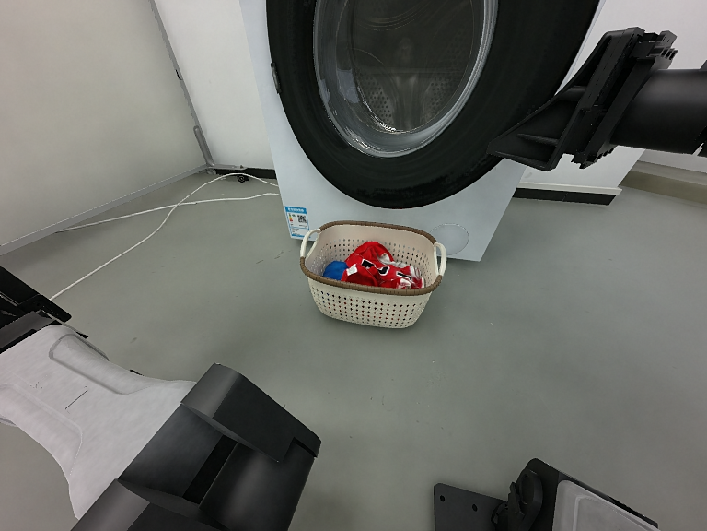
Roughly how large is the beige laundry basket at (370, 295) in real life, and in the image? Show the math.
Actual span ≈ 27.1 cm
Edge pixels: (300, 263), (439, 283)
Span in pixels = √((439 - 300)² + (283 - 263)²) = 140 px
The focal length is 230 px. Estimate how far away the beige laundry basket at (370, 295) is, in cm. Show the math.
Distance from the camera = focal length × actual span / span in pixels = 230 × 27.1 / 140 = 44.5 cm
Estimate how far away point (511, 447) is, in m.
0.355
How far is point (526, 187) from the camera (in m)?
1.045
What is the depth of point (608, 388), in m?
0.423
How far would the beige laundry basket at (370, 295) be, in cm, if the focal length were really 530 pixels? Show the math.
Distance from the camera = focal length × actual span / span in pixels = 530 × 27.1 / 140 = 102.6 cm
